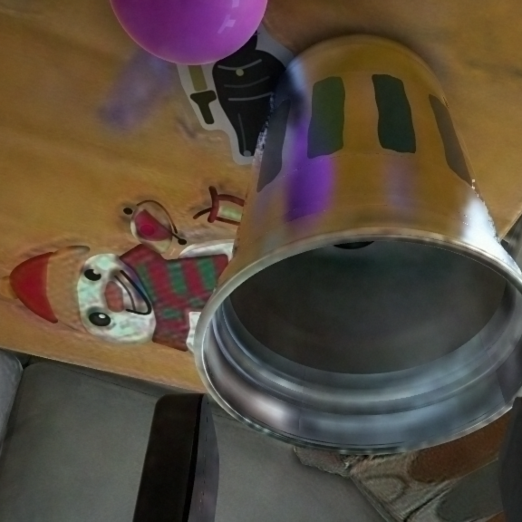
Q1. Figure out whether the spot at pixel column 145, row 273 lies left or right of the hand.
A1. left

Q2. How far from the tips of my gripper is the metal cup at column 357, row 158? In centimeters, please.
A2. 9.9

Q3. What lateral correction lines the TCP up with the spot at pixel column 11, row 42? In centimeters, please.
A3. 11.8 left

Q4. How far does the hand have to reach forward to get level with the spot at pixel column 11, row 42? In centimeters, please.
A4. 18.2

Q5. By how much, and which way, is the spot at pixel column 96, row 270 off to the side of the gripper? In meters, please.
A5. 0.113 left

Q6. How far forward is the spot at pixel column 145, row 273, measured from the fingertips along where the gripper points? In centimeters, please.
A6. 18.4

